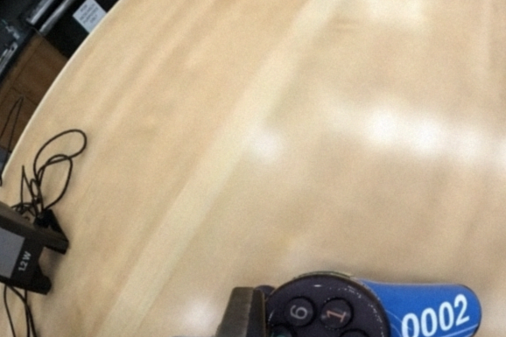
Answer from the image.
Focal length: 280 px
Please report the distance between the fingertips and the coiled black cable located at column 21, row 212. ~31.2 cm
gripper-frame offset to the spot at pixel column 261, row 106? right by 0.2 cm, up by 8.7 cm and forward by 9.6 cm
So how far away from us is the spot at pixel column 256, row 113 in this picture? ~18.1 cm
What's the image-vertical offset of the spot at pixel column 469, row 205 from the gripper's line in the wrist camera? up by 2.6 cm
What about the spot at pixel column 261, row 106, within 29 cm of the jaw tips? yep
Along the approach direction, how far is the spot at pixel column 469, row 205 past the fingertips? ~3.2 cm
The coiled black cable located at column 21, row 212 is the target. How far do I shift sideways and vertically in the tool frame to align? left by 27.1 cm and down by 1.3 cm
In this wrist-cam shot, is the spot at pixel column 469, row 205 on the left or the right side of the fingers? right
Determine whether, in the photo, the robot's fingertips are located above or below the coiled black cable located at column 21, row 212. below
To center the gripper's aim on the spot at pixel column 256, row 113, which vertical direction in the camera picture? up
